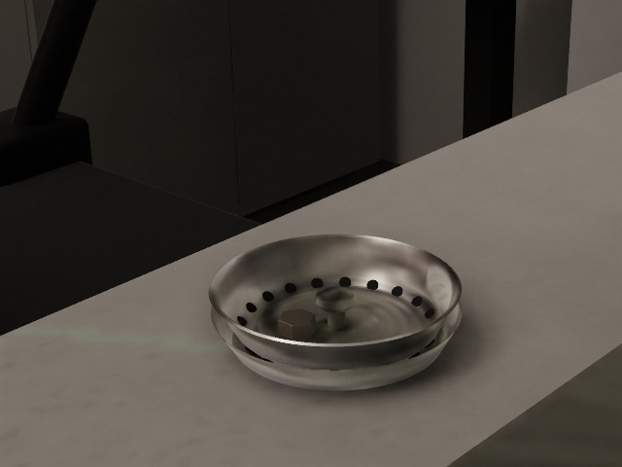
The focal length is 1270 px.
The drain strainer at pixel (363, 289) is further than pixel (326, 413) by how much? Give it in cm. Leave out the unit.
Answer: 6.5
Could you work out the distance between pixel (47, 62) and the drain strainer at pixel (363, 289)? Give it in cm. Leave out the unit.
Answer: 39.7
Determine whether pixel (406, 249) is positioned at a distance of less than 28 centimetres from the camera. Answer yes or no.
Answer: No.
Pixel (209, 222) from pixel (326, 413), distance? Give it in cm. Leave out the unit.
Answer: 34.0
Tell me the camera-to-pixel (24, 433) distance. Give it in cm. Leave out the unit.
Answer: 34.4
